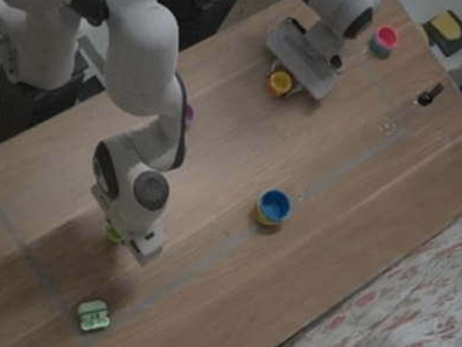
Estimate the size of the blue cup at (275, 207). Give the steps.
Real span ≈ 7.7 cm
Opposite edges: (267, 190), (282, 220)
Span in pixels = √((282 − 267)² + (220 − 190)²) = 34 px
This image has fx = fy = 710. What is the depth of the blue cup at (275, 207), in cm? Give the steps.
Distance = focal length × real span ÷ span in pixels = 710 × 7.7 ÷ 34 = 160.8 cm
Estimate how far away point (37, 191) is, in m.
1.560
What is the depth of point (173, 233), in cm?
161.5
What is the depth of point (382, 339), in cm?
126.6
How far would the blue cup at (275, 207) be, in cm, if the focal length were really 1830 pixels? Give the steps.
Distance = focal length × real span ÷ span in pixels = 1830 × 7.7 ÷ 34 = 414.4 cm
